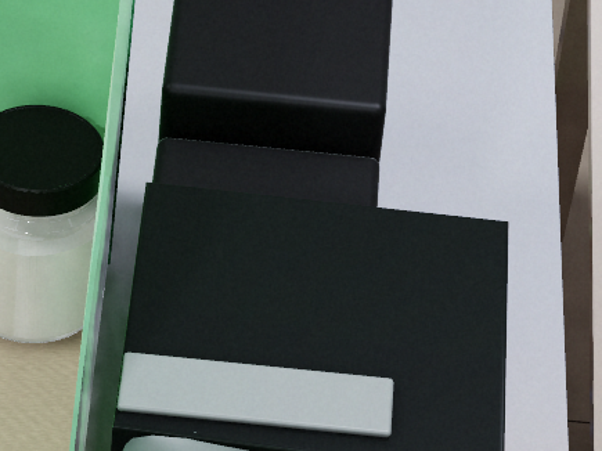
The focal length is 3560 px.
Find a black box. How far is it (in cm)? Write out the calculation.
Location: (280, 64)
Edges: (169, 33), (390, 53)
Size in pixels = sqrt((390 - 169)**2 + (53 - 33)**2) = 222 px
Actual size ~ 16.5 cm
Depth = focal length * actual size / size in pixels = 3560 * 16.5 / 222 = 264.6 cm
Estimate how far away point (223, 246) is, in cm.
235.0
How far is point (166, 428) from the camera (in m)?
2.221
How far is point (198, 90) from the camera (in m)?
2.602
